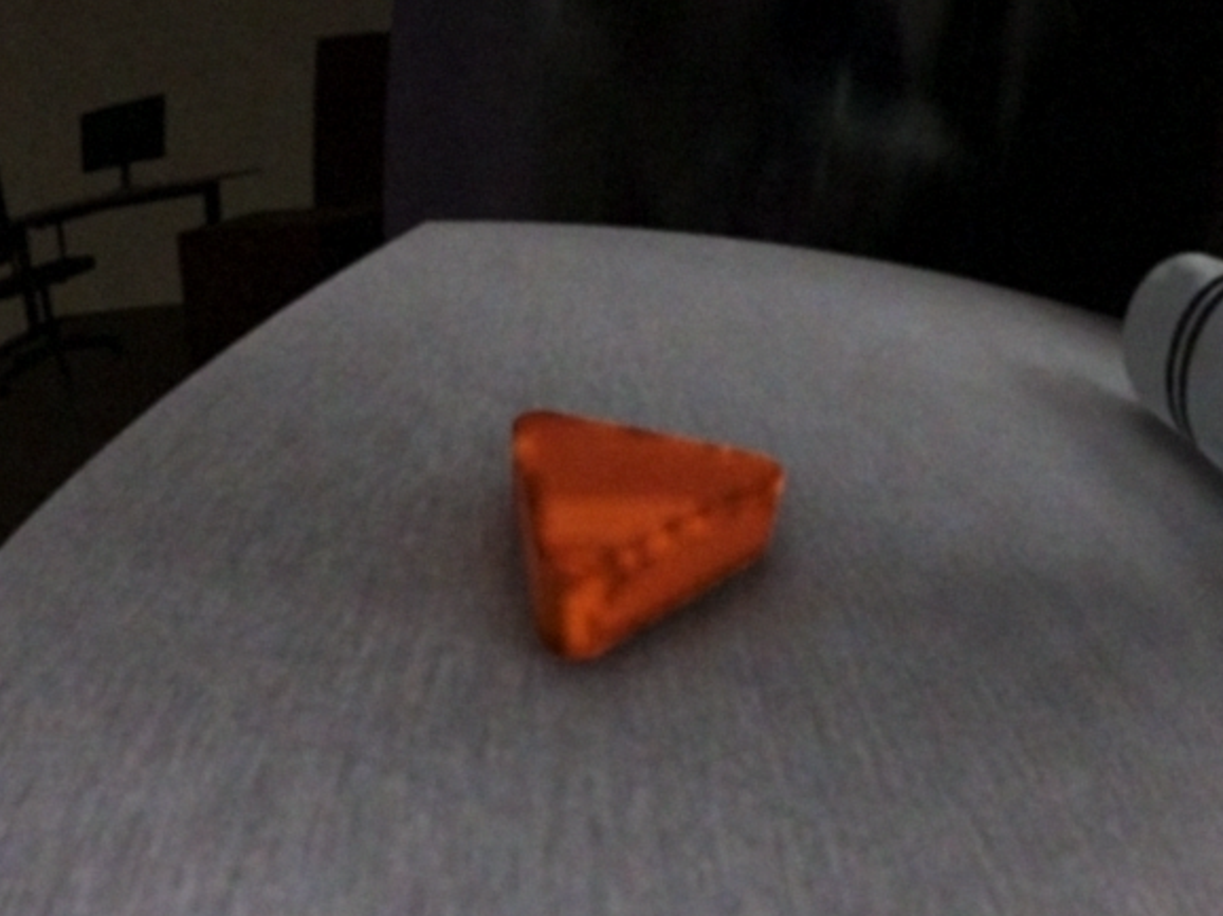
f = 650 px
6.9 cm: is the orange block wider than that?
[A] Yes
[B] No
[B] No
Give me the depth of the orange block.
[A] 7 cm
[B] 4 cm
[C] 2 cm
[A] 7 cm
